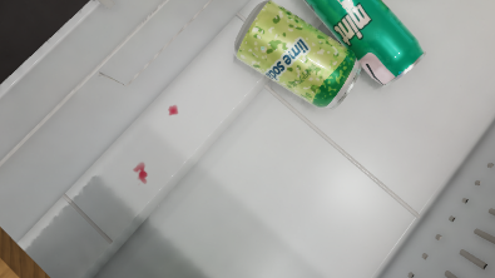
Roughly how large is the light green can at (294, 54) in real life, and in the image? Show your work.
Real span ≈ 11.3 cm
Edges: (244, 22), (350, 90)
Span in the image = √((350 - 244)² + (90 - 22)²) = 126 px
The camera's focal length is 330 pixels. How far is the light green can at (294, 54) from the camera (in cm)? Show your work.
Depth = focal length × real span / span in the image = 330 × 11.3 / 126 = 29.6 cm
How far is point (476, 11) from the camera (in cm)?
38.0
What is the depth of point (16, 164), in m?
0.241
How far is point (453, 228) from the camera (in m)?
0.293
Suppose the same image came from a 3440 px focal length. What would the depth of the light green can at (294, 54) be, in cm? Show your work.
Depth = focal length × real span / span in the image = 3440 × 11.3 / 126 = 308.5 cm
